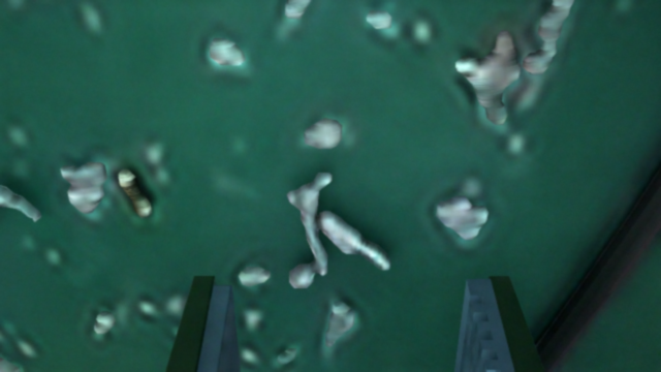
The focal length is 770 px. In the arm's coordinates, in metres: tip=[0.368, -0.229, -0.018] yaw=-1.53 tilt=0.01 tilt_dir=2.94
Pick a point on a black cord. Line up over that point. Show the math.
Black cord: at (572, 324)
Where the gripper would land: (348, 248)
Gap right in the picture ≈ 0.047 m
Gap up in the picture ≈ -0.018 m
Picture right, in the arm's axes = (cos(yaw), sin(yaw)) = (cos(-1.53), sin(-1.53)) = (0.041, -0.999)
Picture up, in the arm's axes = (-sin(yaw), cos(yaw)) = (0.999, 0.041)
Move = gap right × picture right + gap up × picture up = 0.047 × (0.041, -0.999) + (-0.018) × (0.999, 0.041) = (-0.016, -0.048) m
Goal = tip + move = (0.368, -0.229) + (-0.016, -0.048) = (0.352, -0.277) m
Distance to move = √((-0.016)² + (-0.048)²) = 0.051 m
Lined up to begin with (within 0.02 m)? 0.051 ≥ 0.02, so no
